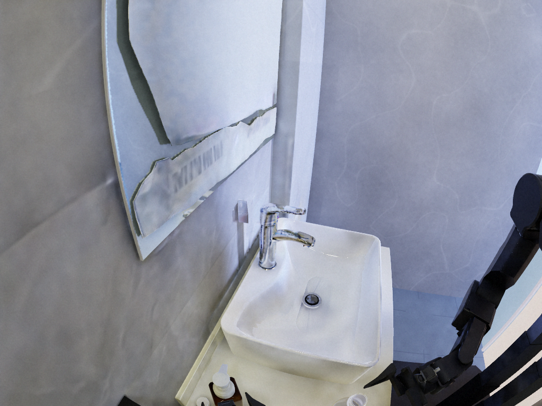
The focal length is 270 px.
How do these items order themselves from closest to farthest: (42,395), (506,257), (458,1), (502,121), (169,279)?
(42,395) → (169,279) → (506,257) → (458,1) → (502,121)

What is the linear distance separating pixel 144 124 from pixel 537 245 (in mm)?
775

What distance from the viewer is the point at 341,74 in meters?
1.10

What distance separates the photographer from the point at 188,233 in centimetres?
42.9

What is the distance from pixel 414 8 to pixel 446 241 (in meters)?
1.24

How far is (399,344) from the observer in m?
1.22

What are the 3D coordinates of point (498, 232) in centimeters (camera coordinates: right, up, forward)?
(134.0, -17.3, 117.4)

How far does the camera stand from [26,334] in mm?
149

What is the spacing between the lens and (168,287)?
391 mm

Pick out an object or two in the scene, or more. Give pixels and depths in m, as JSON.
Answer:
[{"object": "small wall fixture", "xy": [241, 204], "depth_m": 0.625}, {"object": "pale flat panel", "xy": [158, 194], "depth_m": 0.319}, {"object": "white sink basin", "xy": [351, 310], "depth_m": 0.714}, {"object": "chrome tap", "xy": [269, 212], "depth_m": 0.615}]

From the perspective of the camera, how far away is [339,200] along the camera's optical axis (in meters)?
1.42

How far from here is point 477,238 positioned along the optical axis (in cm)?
124.2

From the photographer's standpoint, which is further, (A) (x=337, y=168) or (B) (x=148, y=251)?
(A) (x=337, y=168)

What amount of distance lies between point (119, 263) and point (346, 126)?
3.828 feet

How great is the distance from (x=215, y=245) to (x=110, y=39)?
435 mm

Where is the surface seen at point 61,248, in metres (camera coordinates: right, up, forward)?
(-0.194, -0.042, 0.193)

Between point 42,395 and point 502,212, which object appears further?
point 502,212

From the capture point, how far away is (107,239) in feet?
0.83
